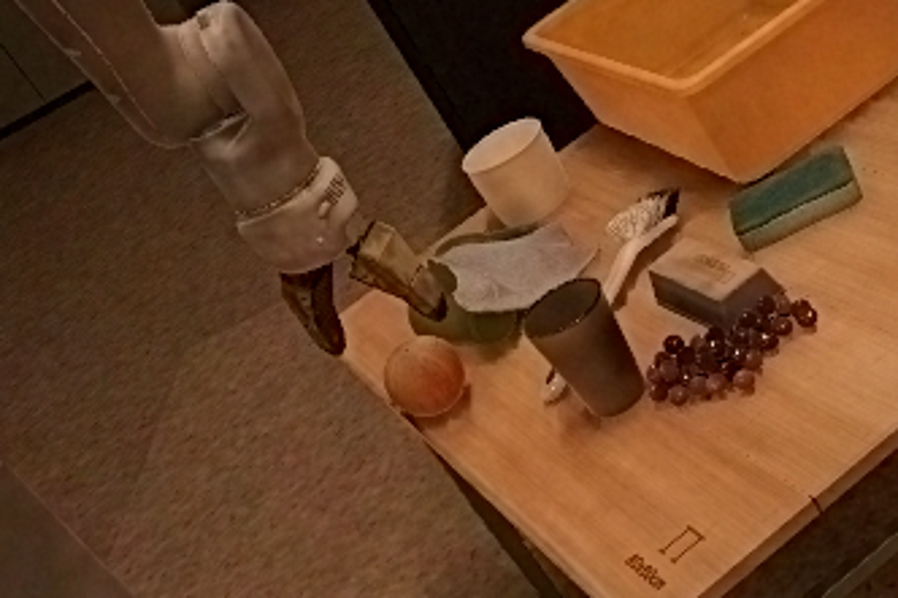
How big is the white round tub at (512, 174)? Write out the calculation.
Physical size ~ 9.0 cm
Endpoints: (481, 194), (557, 153)
Size in the image = sqrt((557 - 481)**2 + (194 - 153)**2) = 86 px
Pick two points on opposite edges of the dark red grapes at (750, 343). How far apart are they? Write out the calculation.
Physical size ~ 14.4 cm
Endpoints: (649, 387), (816, 316)
Size in the image = sqrt((816 - 649)**2 + (387 - 316)**2) = 181 px
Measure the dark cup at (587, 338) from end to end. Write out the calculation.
Physical size ~ 11.6 cm
Endpoints: (547, 292), (640, 399)
Size in the image = sqrt((640 - 547)**2 + (399 - 292)**2) = 142 px
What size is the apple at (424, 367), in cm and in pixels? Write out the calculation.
Physical size ~ 7.2 cm
Endpoints: (424, 335), (424, 416)
Size in the image = 416 - 335 = 81 px
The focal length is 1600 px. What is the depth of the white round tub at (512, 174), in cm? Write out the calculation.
Depth = focal length * physical size / size in the image = 1600 * 9.0 / 86 = 167.4 cm
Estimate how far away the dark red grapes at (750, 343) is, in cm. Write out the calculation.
Depth = focal length * physical size / size in the image = 1600 * 14.4 / 181 = 127.3 cm
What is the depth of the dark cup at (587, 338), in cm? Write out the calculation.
Depth = focal length * physical size / size in the image = 1600 * 11.6 / 142 = 130.7 cm
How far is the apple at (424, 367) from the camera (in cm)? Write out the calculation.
Depth = focal length * physical size / size in the image = 1600 * 7.2 / 81 = 142.2 cm
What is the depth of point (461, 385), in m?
1.438
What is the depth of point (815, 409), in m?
1.175
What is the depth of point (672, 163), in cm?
163.5
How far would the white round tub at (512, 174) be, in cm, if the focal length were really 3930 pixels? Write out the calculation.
Depth = focal length * physical size / size in the image = 3930 * 9.0 / 86 = 411.3 cm
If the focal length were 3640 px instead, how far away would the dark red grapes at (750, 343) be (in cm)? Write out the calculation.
Depth = focal length * physical size / size in the image = 3640 * 14.4 / 181 = 289.6 cm
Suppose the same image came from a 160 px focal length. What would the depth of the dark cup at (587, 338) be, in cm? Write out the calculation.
Depth = focal length * physical size / size in the image = 160 * 11.6 / 142 = 13.1 cm
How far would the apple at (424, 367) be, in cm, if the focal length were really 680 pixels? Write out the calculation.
Depth = focal length * physical size / size in the image = 680 * 7.2 / 81 = 60.4 cm
